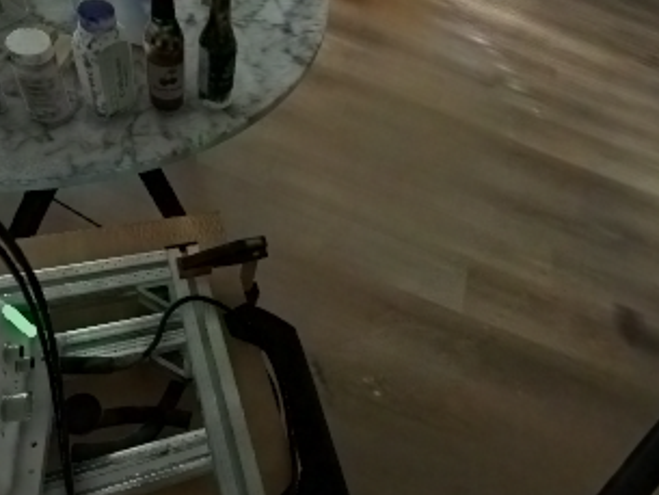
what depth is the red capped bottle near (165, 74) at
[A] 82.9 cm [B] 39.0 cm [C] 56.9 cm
C
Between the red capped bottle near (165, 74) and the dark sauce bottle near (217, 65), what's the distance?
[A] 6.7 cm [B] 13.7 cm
A
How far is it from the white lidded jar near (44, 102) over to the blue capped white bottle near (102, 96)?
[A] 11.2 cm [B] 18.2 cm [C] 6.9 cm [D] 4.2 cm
C
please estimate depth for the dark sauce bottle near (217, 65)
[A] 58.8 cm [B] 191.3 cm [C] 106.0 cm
A
